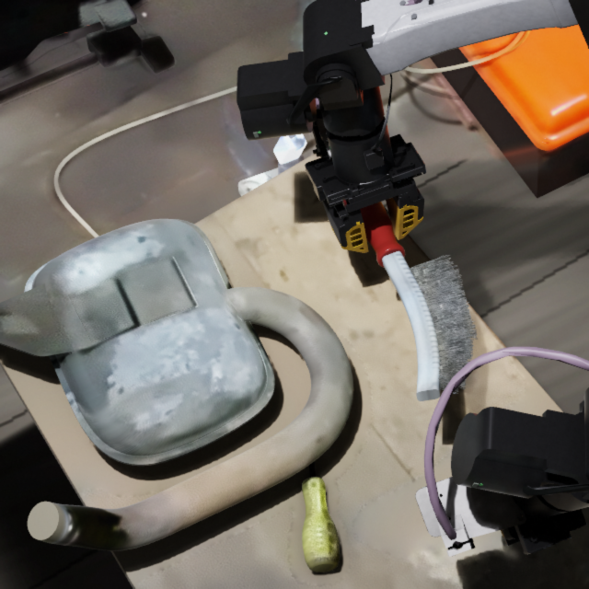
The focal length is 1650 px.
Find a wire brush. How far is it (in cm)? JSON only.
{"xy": [451, 346], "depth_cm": 152.4}
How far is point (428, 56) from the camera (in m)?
1.43
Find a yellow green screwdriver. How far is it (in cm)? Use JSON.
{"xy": [322, 556], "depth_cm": 153.1}
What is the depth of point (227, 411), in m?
1.57
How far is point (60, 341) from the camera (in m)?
1.59
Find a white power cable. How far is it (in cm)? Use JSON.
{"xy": [55, 179], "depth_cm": 206.9}
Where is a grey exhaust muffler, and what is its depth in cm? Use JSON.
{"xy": [135, 286], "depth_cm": 160.9}
